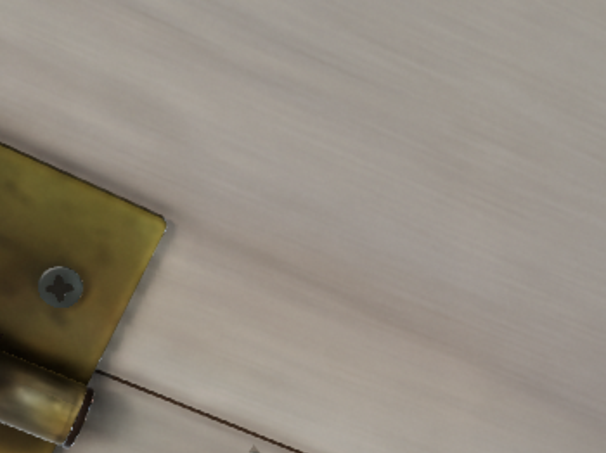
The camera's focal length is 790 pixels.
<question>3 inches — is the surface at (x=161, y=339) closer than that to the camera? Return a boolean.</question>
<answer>false</answer>
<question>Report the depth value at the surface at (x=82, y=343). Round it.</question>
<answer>about 6 inches</answer>
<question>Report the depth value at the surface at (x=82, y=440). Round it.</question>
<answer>about 6 inches</answer>
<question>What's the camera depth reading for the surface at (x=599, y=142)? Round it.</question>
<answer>about 6 inches</answer>
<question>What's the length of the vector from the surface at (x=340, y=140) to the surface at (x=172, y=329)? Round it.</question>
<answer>about 2 inches</answer>
